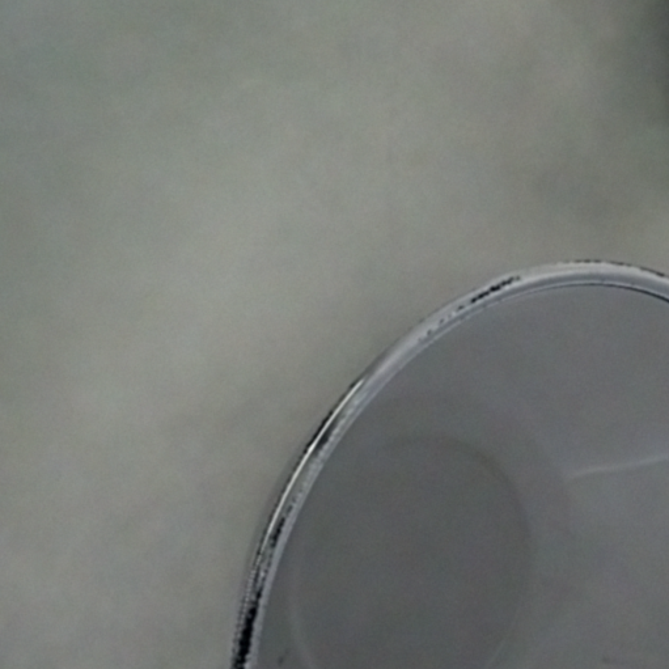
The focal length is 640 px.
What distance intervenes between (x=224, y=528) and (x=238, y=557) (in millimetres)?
12

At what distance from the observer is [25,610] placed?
176 mm

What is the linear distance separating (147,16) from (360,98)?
7.8 centimetres

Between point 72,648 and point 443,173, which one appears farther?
point 443,173

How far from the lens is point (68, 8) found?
7.96 inches

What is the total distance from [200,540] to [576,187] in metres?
0.214

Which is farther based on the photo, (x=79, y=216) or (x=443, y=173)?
(x=443, y=173)

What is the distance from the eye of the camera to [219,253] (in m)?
0.220

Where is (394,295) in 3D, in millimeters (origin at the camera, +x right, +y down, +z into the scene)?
(20, -12, 254)

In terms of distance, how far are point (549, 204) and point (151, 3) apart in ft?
0.564

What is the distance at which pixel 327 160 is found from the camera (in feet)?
0.800

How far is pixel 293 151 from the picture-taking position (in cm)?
23.7

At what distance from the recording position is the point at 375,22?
258 mm

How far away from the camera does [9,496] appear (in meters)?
0.178

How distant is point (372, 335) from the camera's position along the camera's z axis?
248 millimetres

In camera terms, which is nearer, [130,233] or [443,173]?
[130,233]

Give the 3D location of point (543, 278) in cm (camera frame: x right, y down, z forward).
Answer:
(5.1, -1.2, 18.0)
